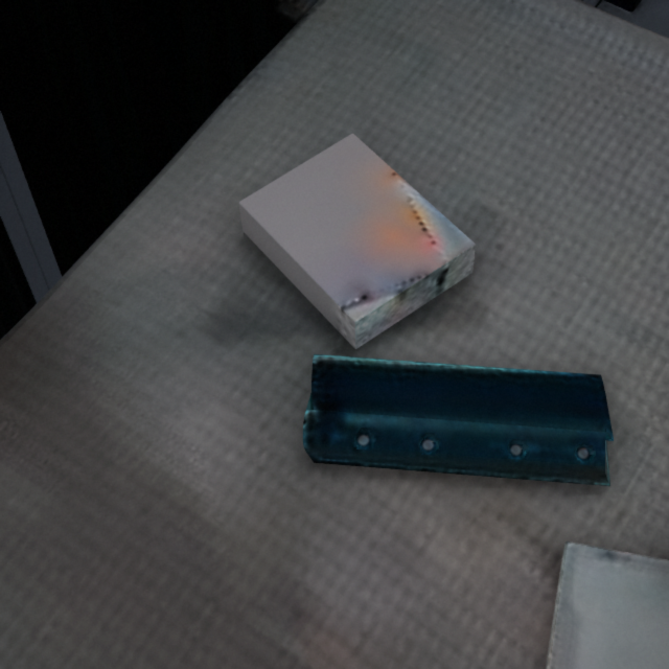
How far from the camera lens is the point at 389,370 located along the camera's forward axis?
0.740 metres

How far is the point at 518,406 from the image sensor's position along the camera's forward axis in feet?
2.359

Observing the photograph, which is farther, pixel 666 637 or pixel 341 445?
pixel 341 445

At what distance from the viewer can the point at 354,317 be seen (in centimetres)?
75.1

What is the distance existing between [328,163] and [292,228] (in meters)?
0.058

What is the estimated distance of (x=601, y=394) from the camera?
0.723 m

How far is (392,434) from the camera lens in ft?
2.341

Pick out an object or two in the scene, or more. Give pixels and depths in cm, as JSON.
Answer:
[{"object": "dark teal half-cylinder", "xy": [525, 416], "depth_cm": 71.7}, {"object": "white box", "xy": [409, 253], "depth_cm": 77.6}]

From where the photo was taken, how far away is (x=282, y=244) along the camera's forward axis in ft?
2.571

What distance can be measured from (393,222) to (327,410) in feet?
0.451

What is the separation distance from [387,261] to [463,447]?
5.21 inches

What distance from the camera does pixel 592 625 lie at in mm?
660

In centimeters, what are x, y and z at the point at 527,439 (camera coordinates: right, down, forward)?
(10.8, 5.9, 70.8)

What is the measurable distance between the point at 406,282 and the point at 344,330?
0.157ft

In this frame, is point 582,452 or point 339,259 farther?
point 339,259

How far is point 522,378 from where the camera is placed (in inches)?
28.90

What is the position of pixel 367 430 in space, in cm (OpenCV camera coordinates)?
(1.9, 5.4, 71.7)
